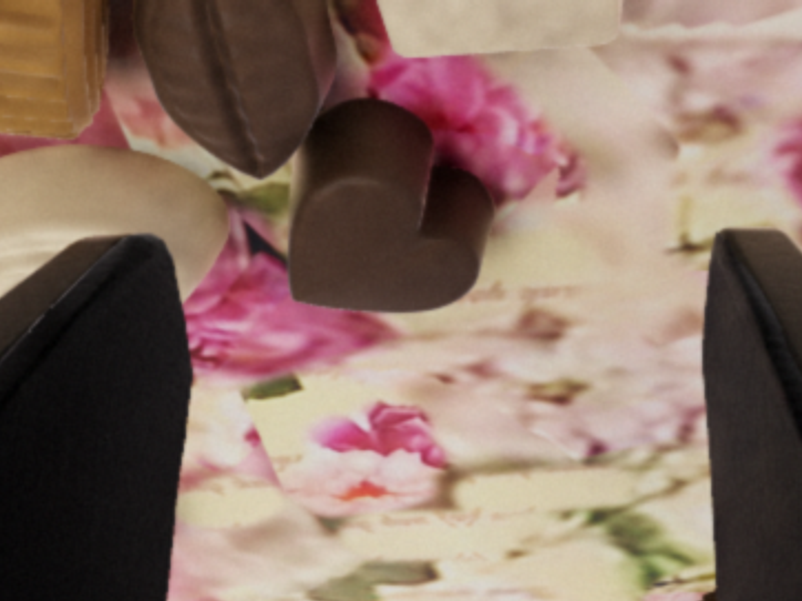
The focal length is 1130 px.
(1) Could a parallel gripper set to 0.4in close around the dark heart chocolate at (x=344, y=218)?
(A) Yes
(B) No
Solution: (B) No
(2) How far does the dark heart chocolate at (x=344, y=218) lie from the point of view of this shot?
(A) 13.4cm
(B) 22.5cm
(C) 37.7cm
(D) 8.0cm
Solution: (A) 13.4cm
